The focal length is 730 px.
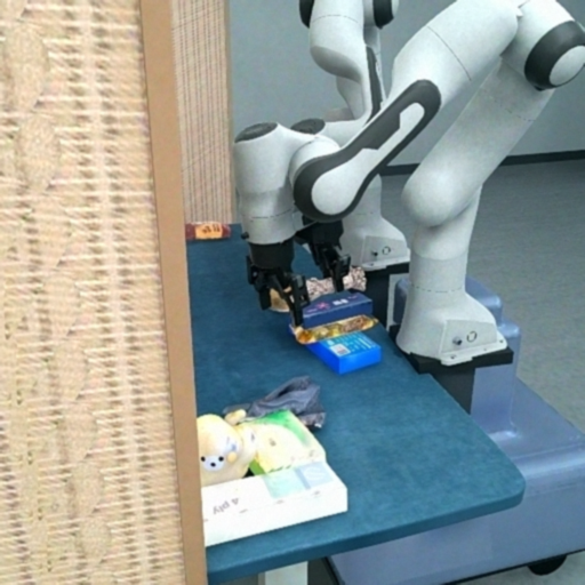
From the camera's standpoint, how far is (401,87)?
1041 mm

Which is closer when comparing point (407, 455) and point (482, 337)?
point (407, 455)

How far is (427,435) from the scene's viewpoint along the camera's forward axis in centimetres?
124.0

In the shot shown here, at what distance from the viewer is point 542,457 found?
1719 mm

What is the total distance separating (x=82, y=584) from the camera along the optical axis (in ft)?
2.826

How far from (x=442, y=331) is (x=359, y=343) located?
16.9cm

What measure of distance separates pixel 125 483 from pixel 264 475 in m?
0.298

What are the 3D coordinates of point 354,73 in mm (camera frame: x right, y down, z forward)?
(122, -430, 1428)

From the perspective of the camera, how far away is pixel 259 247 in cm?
117.1

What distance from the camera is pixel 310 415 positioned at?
1.240 meters

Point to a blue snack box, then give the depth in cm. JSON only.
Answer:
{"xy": [351, 349], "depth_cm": 144.7}

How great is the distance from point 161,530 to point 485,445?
1.945 ft

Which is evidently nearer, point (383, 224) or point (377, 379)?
point (377, 379)

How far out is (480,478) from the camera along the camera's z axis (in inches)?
44.76

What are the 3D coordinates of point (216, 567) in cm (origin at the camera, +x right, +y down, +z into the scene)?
(-10.1, 36.6, 96.8)

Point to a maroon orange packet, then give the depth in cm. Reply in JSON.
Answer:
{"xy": [197, 229], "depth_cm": 212.8}

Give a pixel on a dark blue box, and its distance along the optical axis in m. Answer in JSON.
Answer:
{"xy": [352, 302], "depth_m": 1.501}

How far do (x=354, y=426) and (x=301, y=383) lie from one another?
130 mm

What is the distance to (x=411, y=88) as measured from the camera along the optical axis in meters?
1.029

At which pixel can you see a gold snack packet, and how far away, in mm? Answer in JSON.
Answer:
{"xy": [320, 330], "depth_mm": 1467}

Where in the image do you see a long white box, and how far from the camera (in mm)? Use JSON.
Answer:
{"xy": [299, 489], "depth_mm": 1049}

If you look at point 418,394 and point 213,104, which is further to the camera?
point 213,104
